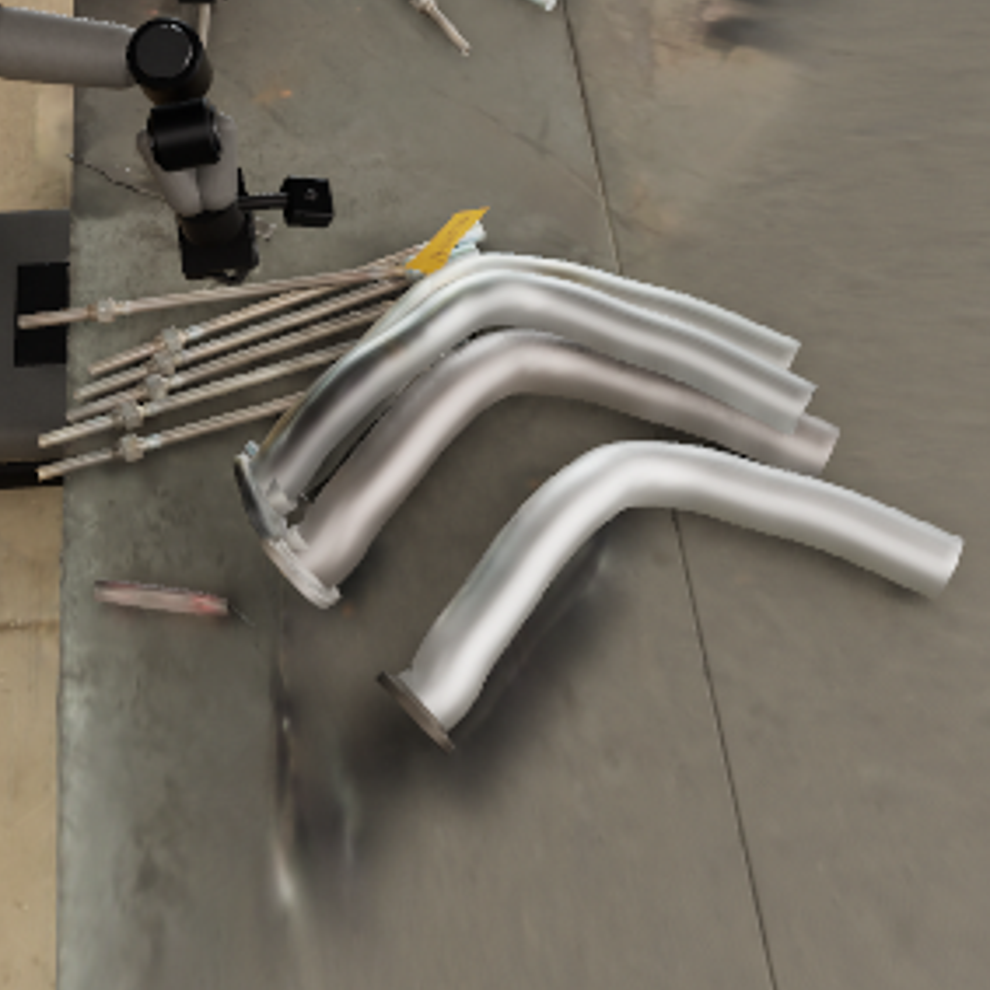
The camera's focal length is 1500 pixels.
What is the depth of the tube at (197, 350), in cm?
154.8
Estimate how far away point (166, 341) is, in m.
1.510
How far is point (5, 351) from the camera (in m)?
2.385
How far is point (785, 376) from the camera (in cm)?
140.9
